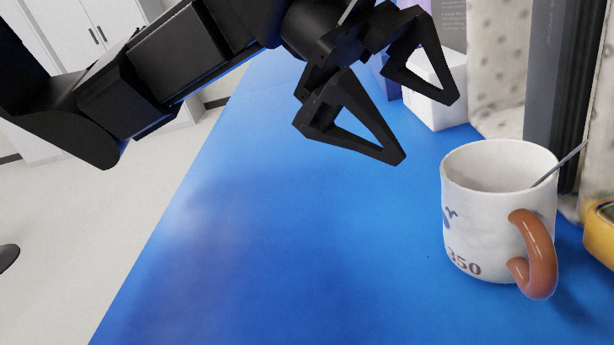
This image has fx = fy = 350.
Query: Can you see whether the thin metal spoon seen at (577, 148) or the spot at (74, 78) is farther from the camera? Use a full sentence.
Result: In terms of distance to the camera, between the thin metal spoon seen at (577, 148) and the spot at (74, 78) the larger belongs to the spot at (74, 78).
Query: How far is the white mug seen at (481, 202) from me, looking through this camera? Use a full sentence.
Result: Measured from the camera, the white mug seen at (481, 202) is 24.7 cm away.
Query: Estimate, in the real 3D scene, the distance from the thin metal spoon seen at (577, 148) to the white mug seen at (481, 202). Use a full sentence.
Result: The thin metal spoon seen at (577, 148) and the white mug seen at (481, 202) are 6.6 cm apart.
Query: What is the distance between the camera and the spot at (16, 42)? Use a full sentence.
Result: In this image, the depth of the spot at (16, 42) is roughly 42.4 cm.
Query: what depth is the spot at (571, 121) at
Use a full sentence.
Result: The estimated depth of the spot at (571, 121) from the camera is 27.6 cm.
